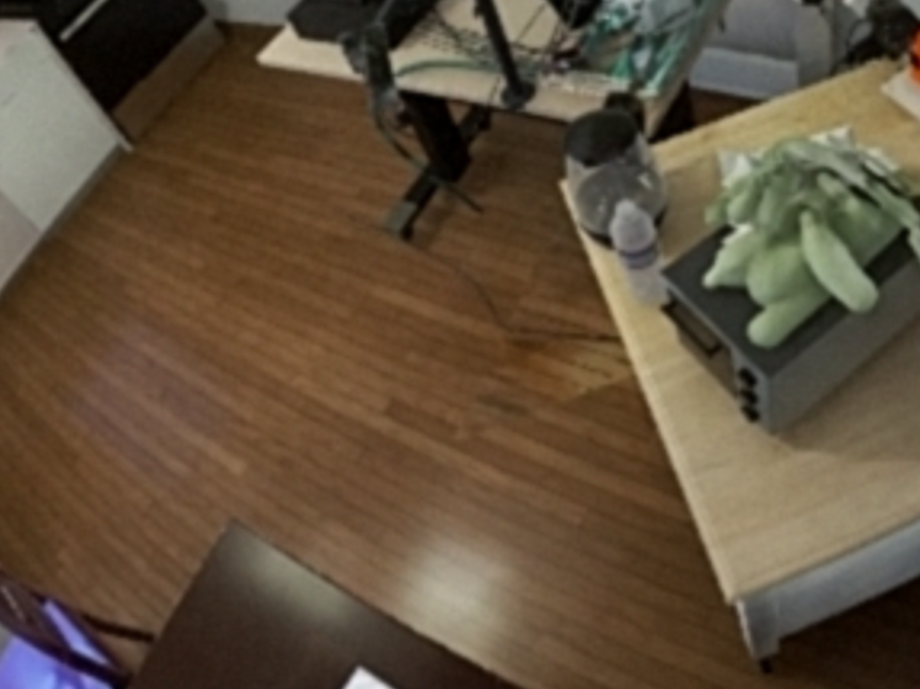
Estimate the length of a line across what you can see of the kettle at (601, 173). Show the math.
Actual span: about 14.0 cm
Edges: (568, 183), (656, 158)
Span in the image = sqrt((656 - 568)^2 + (183 - 158)^2) = 91 px
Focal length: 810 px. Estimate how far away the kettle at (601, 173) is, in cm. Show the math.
Distance from the camera = focal length * actual span / span in the image = 810 * 14.0 / 91 = 124.6 cm
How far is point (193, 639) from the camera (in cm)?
122.8
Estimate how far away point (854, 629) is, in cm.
165.7
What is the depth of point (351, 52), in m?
1.335
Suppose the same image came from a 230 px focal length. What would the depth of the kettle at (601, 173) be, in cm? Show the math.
Distance from the camera = focal length * actual span / span in the image = 230 * 14.0 / 91 = 35.4 cm
